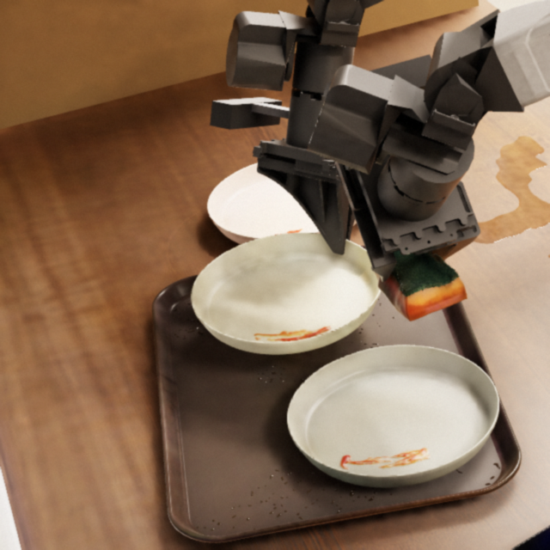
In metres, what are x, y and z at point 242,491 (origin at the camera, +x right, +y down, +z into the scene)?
(-0.027, 0.184, 1.264)

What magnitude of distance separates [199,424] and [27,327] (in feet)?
0.894

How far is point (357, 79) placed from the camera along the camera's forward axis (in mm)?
1121

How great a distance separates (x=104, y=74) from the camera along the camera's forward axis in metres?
1.947

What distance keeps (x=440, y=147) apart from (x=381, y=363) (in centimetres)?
31.3

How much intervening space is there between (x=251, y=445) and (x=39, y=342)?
0.988 feet

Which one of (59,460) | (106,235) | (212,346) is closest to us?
(59,460)

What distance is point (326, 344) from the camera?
4.483ft

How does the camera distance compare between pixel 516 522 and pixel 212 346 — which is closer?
pixel 516 522

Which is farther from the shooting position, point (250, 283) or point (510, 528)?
point (250, 283)

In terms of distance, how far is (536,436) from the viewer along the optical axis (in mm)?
1277

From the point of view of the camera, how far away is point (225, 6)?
195.0cm

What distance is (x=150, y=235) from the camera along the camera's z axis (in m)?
1.657

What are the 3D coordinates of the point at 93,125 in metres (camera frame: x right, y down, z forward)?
(-0.234, -0.192, 1.913)

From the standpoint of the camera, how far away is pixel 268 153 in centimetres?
148.3

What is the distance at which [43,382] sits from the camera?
4.736ft

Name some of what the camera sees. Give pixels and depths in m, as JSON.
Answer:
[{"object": "pale grey green dirty plate", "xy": [359, 433], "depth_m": 1.301}]

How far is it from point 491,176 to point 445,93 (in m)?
0.604
